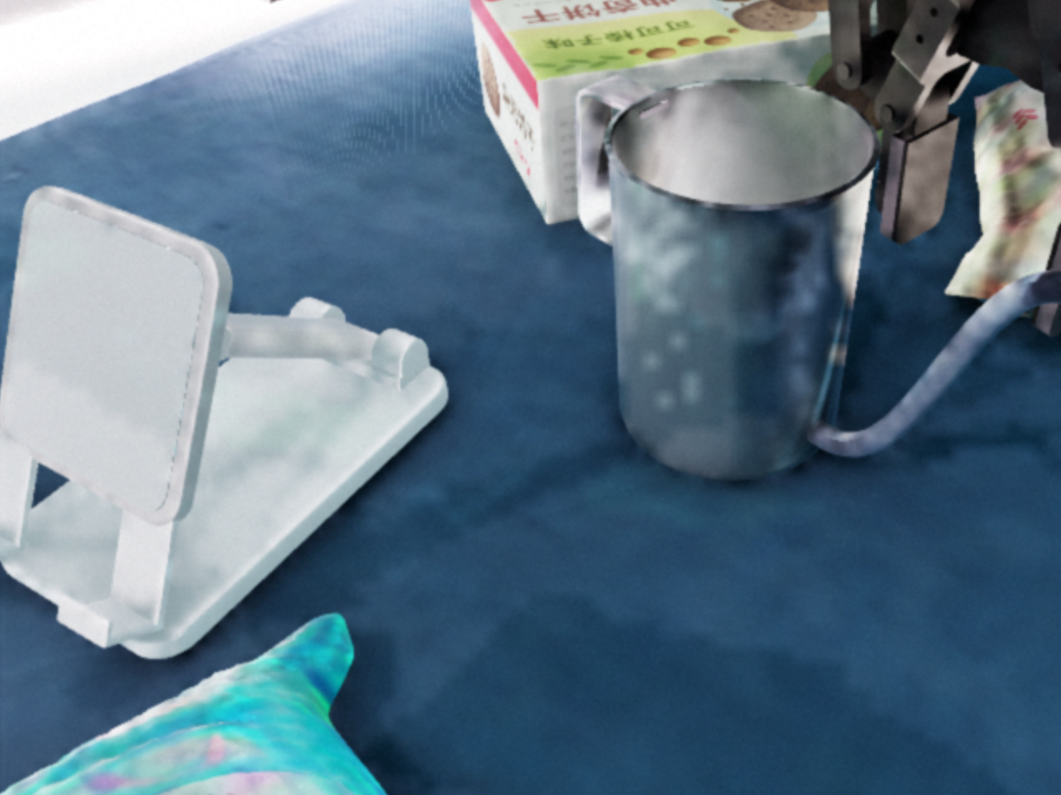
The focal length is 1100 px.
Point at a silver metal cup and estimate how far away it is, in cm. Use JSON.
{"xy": [739, 282], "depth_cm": 25.3}
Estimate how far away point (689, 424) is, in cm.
28.7
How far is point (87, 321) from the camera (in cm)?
24.8
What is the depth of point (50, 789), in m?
0.18
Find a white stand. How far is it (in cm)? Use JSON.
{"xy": [125, 415], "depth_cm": 24.5}
